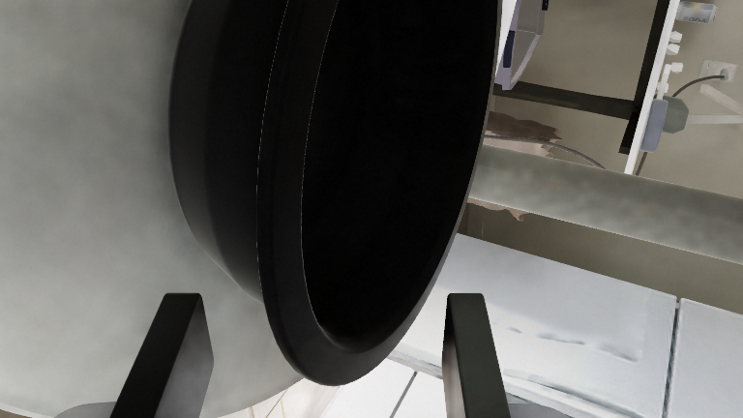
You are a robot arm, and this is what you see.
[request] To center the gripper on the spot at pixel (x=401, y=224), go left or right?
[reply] Hmm, right.
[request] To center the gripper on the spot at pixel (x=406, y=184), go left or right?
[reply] Hmm, right.
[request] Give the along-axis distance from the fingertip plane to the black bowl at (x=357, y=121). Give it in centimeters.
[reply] I'd say 16.2 centimeters.
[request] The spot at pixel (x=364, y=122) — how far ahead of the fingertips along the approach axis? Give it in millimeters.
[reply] About 164 millimeters.
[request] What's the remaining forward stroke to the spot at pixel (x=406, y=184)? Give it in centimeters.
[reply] 14.6 centimeters forward.
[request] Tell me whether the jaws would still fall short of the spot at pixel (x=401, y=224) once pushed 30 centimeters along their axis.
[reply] No
